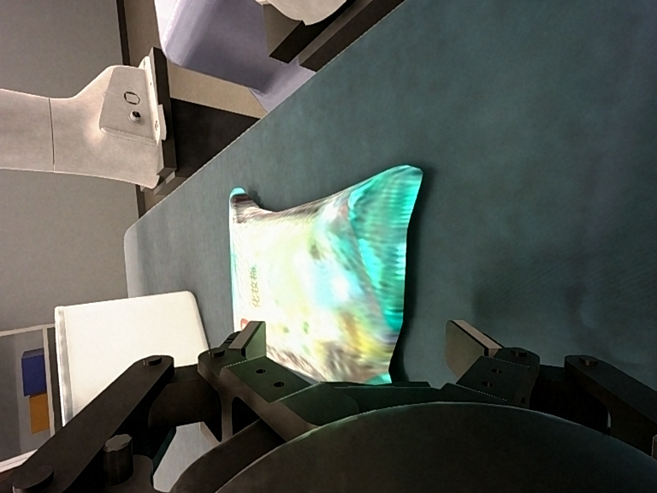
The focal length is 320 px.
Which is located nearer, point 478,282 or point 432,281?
point 478,282

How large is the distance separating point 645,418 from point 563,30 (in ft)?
0.487

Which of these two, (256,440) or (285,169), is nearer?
(256,440)

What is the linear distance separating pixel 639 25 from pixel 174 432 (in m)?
0.218

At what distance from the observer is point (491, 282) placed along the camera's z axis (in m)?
0.164

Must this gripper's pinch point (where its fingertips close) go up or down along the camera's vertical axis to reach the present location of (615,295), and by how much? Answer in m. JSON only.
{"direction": "up", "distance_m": 0.025}

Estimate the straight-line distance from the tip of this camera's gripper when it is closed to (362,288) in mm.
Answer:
42

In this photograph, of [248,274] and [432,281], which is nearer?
[432,281]

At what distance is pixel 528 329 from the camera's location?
0.153m

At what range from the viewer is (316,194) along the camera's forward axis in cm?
26.5

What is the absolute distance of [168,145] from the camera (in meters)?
0.528

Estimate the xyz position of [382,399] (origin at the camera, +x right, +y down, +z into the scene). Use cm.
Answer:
(1.4, 3.9, 8.1)

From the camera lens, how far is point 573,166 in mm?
136

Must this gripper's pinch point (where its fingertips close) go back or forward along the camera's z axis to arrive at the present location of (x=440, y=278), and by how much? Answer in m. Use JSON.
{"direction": "forward", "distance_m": 0.027}

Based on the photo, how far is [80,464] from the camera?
0.058 metres

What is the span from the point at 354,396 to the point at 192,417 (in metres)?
0.054

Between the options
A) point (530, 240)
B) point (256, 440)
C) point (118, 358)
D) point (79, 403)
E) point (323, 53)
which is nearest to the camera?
point (256, 440)

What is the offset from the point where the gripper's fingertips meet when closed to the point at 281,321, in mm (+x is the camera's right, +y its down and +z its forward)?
(-50, 14, 91)

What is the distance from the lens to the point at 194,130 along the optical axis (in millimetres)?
574

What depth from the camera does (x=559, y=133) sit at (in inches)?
5.49

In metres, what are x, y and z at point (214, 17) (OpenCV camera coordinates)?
(-0.142, -0.285, 0.398)

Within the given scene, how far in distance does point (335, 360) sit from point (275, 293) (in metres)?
0.071

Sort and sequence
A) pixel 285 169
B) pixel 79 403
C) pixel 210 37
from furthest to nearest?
pixel 210 37 → pixel 79 403 → pixel 285 169

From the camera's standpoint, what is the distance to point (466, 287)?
0.174 metres

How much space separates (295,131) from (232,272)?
0.495ft

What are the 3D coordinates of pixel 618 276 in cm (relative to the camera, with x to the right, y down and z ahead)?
(11.6, 1.2, 12.8)

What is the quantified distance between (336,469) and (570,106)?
169 millimetres
